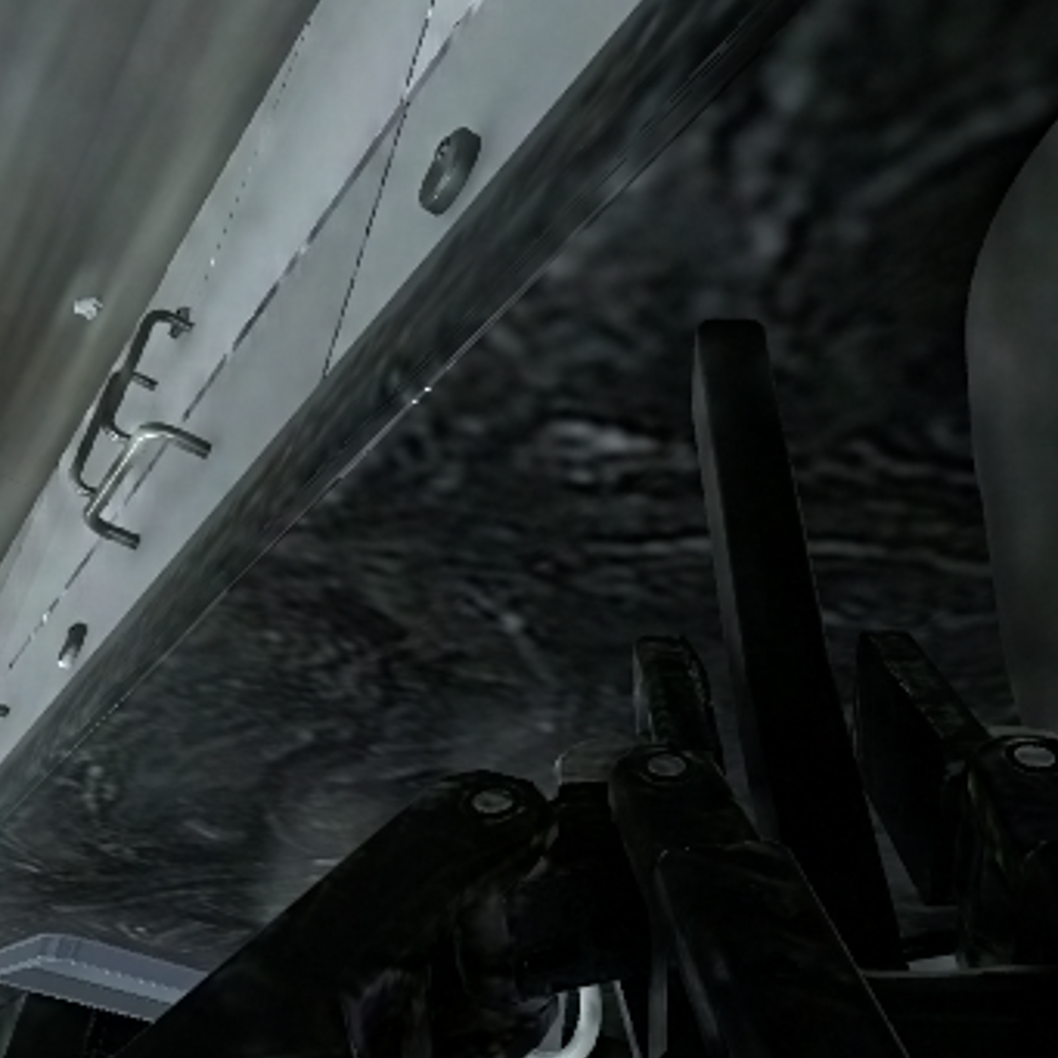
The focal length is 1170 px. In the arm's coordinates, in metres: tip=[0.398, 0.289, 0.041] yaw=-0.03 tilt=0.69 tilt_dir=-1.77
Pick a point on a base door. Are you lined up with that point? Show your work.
Base door: pixel (367, 94)
Spot straight below the gripper: (774, 498)
Error right in the picture ≈ -0.164 m
Error up in the picture ≈ -0.177 m (measured parallel to the ground, though from here the point appears above the landing spot)
Picture right, in the arm's axes = (cos(yaw), sin(yaw)) = (cos(-0.03), sin(-0.03)) = (1.000, -0.030)
Picture up, in the arm's axes = (-sin(yaw), cos(yaw)) = (0.030, 1.000)
Move = error right × picture right + error up × picture up = -0.164 × (1.000, -0.030) + (-0.177) × (0.030, 1.000) = (-0.169, -0.172) m
Target = tip + move = (0.398, 0.289) + (-0.169, -0.172) = (0.229, 0.117) m
Distance to move = √((-0.169)² + (-0.172)²) = 0.241 m
Lined up (within 0.02 m)? 0.241 ≥ 0.02, so no
